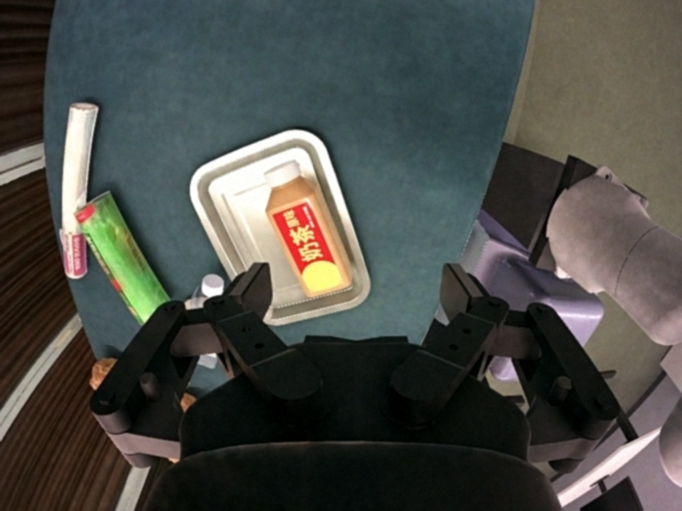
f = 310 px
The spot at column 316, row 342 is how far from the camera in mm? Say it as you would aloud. Eighty-six millimetres
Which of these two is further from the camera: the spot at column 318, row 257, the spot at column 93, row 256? The spot at column 93, row 256
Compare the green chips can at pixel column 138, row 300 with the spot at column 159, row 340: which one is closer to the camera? The spot at column 159, row 340
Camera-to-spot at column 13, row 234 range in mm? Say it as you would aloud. Three hundred twenty-six millimetres
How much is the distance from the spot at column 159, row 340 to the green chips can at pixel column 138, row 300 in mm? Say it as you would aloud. Three hundred seventy-one millimetres
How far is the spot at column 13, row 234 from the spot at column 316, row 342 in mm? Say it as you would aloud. Six hundred thirty-six millimetres
